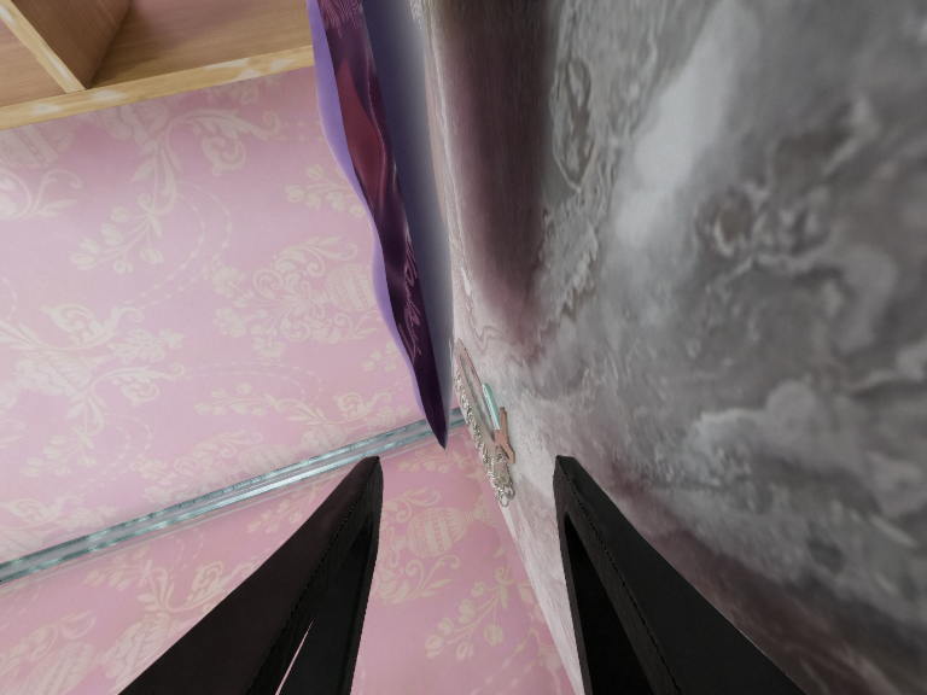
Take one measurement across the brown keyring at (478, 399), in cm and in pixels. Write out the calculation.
Physical size ≈ 14.9 cm
Opposite edges: (457, 339), (514, 495)
Size in pixels = √((514 − 457)² + (495 − 339)²) = 166 px
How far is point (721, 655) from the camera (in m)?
0.047
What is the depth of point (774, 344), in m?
0.044
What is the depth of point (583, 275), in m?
0.083
